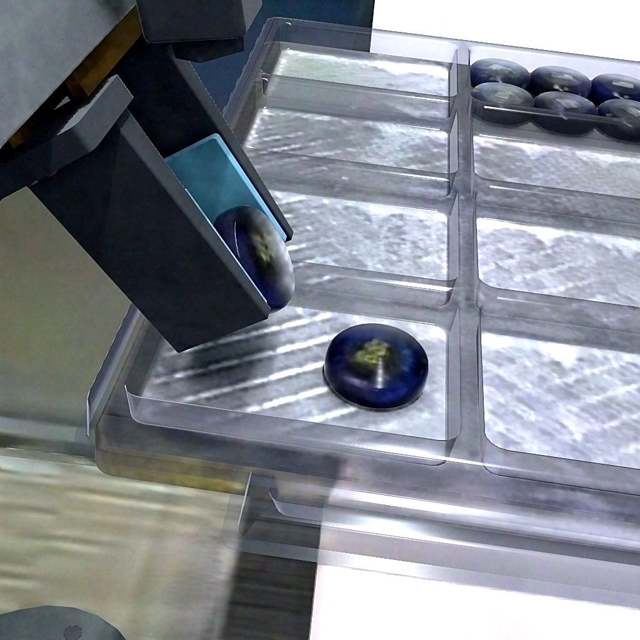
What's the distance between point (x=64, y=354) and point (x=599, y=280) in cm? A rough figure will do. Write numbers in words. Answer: Ninety-four centimetres.
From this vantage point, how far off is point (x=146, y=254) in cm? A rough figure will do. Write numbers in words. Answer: Twenty-one centimetres.
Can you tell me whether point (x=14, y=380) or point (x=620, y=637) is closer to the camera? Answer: Point (x=620, y=637).
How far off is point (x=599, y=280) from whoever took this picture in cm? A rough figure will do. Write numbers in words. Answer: Thirty-one centimetres.
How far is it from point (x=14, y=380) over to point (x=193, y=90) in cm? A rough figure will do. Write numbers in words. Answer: One hundred three centimetres.
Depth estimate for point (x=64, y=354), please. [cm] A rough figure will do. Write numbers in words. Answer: One hundred thirteen centimetres.
